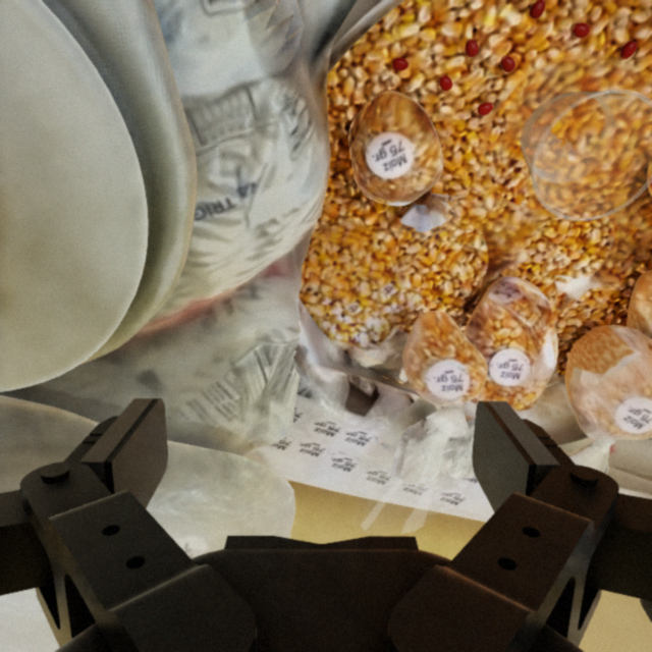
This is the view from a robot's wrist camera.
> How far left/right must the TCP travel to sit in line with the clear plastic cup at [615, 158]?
Right by 7.6 inches
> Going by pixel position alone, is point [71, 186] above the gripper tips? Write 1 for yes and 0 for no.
1
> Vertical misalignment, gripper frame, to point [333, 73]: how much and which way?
Up by 5.3 inches
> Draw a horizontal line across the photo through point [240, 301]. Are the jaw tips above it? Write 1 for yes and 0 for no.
0
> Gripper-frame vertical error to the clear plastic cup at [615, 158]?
Up by 3.3 inches
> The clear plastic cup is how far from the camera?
13.7 inches
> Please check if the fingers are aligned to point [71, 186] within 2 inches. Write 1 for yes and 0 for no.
0
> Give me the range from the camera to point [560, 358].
19.1 inches
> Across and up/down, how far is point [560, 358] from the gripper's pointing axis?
Right by 8.6 inches / down by 3.4 inches
